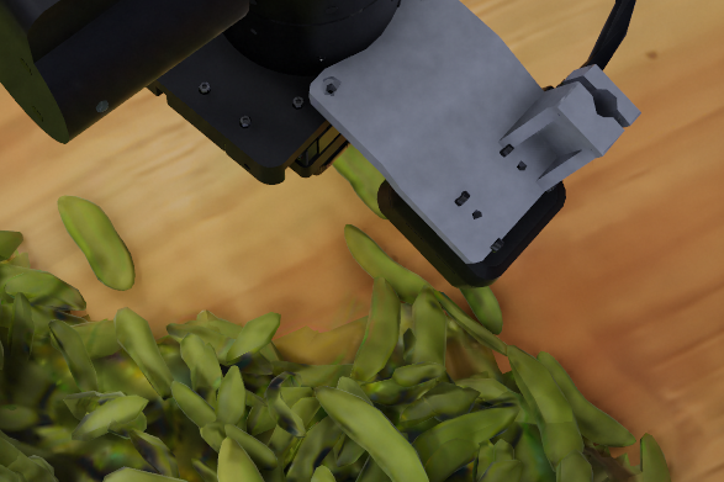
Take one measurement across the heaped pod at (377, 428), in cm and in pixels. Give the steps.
Physical size ≈ 1.2 cm
Edge pixels: (360, 445), (388, 418)
Size in the image = √((388 − 360)² + (445 − 418)²) = 39 px
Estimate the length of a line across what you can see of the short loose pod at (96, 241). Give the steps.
Physical size ≈ 1.3 cm
Edge pixels: (82, 251), (115, 229)
Size in the image = √((115 − 82)² + (251 − 229)²) = 40 px
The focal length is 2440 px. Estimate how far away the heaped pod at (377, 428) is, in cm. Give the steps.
Depth = focal length × physical size / size in the image = 2440 × 1.2 / 39 = 75.1 cm
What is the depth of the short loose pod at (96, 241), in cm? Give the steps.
Depth = focal length × physical size / size in the image = 2440 × 1.3 / 40 = 79.3 cm
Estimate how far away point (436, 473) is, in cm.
74.7
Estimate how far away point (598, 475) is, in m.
0.76
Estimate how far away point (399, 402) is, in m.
0.77
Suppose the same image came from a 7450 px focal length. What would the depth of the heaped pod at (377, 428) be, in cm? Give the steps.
Depth = focal length × physical size / size in the image = 7450 × 1.2 / 39 = 229.2 cm
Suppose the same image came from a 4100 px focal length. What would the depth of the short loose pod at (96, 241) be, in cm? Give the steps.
Depth = focal length × physical size / size in the image = 4100 × 1.3 / 40 = 133.2 cm
